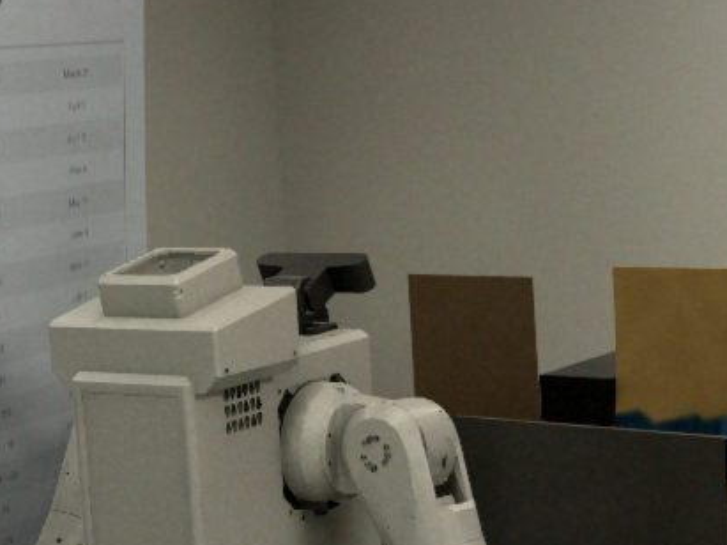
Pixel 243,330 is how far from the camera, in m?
2.46m
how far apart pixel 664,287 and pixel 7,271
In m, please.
1.04m
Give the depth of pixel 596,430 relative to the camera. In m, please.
3.16m
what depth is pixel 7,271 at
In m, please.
2.84m
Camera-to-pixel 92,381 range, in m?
2.53m
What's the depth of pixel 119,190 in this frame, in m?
3.05m
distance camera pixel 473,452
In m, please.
3.31m
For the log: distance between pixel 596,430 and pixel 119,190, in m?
0.80m
